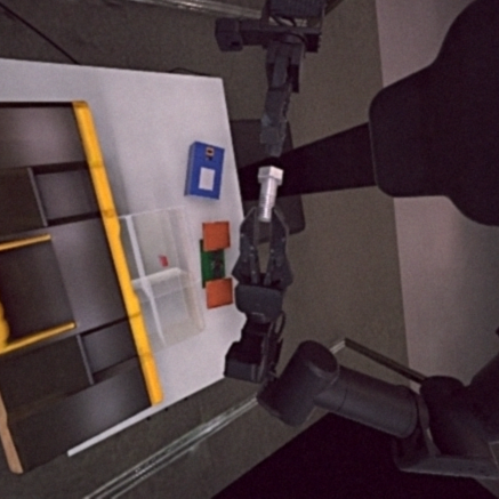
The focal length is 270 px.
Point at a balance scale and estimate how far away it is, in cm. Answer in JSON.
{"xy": [219, 286], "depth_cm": 69.4}
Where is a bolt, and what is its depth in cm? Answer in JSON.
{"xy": [265, 209], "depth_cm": 39.0}
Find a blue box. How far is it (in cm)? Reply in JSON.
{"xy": [206, 168], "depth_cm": 65.6}
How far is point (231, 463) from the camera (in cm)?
145.5
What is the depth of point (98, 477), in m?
1.140
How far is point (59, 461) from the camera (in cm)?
107.0
